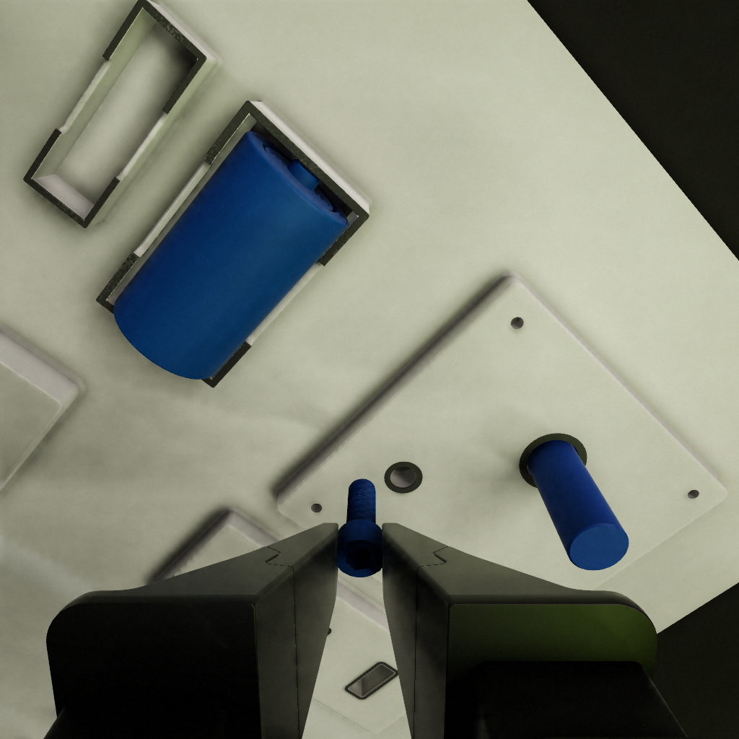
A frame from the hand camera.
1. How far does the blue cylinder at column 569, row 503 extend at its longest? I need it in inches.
1.7 in
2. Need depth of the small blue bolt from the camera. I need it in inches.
5.8 in
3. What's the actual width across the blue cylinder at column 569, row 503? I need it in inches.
0.6 in
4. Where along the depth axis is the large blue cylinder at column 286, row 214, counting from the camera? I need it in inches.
5.1 in
